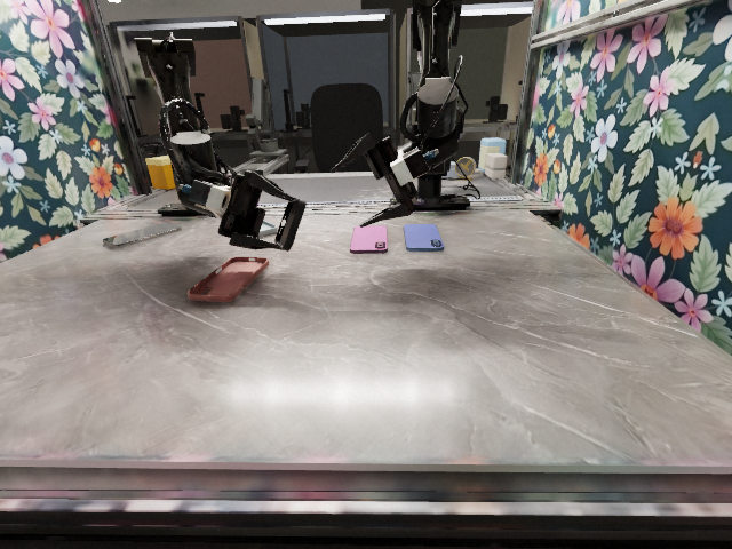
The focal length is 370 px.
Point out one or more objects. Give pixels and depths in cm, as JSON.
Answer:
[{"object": "pink phone case", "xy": [229, 276], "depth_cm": 62.5}]

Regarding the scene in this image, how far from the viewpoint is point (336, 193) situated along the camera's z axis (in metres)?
1.178

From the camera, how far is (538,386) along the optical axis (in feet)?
1.214

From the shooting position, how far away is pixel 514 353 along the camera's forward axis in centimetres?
41.6

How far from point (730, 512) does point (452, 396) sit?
0.691 feet

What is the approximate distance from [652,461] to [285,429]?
0.300 metres

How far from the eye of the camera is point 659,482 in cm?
29.5

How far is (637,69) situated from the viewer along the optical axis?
2.150 feet

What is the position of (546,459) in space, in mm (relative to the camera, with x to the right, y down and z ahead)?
(144, 148, 298)

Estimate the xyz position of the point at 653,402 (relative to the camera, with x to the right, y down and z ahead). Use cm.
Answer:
(26.8, 11.9, 34.7)

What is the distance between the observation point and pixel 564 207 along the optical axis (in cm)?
91.5

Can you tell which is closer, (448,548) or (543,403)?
(448,548)

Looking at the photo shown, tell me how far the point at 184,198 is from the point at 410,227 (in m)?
0.443

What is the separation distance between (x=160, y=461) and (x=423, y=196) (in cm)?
78.8

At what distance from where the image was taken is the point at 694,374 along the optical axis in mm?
378

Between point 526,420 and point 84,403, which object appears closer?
point 526,420

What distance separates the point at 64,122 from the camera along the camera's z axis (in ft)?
3.138

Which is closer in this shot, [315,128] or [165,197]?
[165,197]
